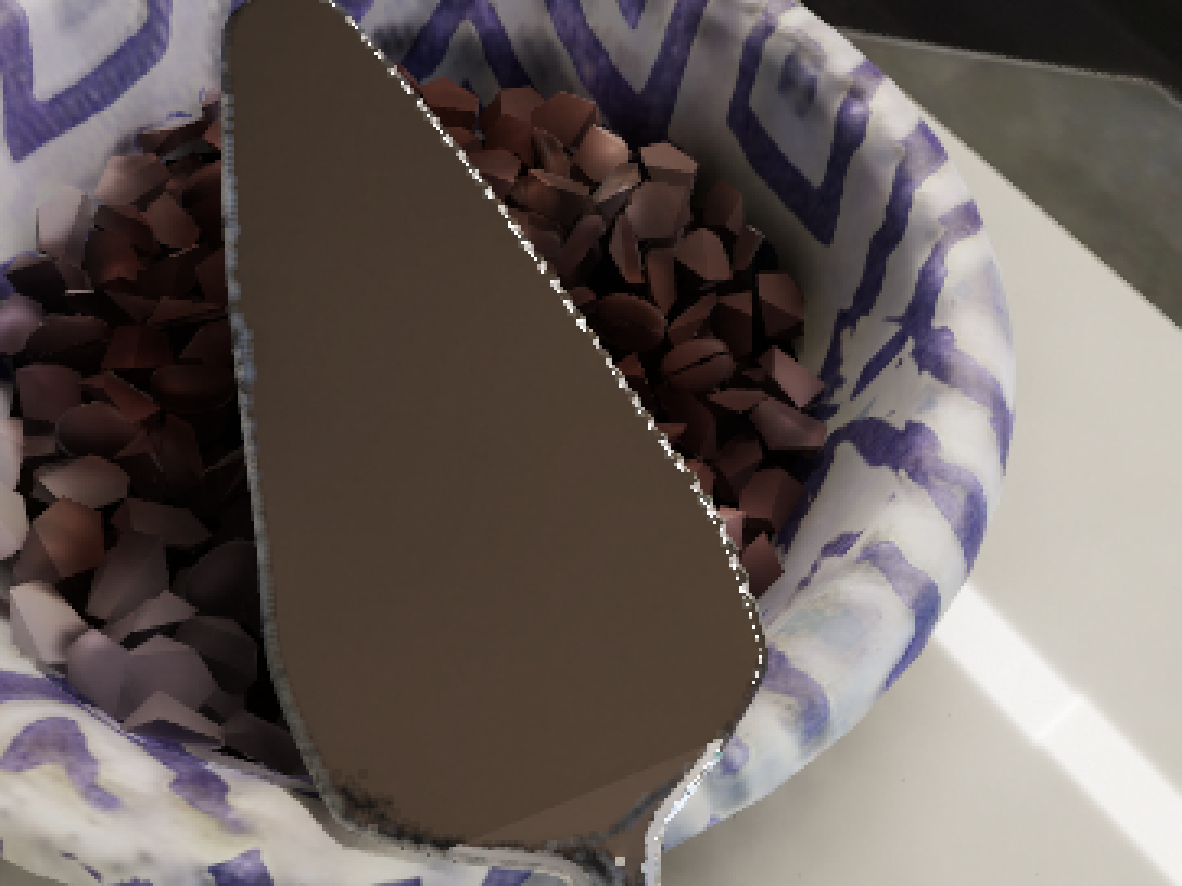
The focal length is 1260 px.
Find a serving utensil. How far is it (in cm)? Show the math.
Pixel: (434, 376)
Edges: (273, 689), (764, 638)
Apparent size = √((764 − 273)² + (689 − 638)²) = 494 px
True size ≈ 4.8 cm
Depth = focal length × true size / apparent size = 1260 × 4.8 / 494 = 12.2 cm
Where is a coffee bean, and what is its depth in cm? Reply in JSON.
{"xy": [701, 366], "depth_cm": 17.5}
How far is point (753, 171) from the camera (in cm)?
18.9
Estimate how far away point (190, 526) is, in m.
0.154
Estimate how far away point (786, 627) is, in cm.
13.6
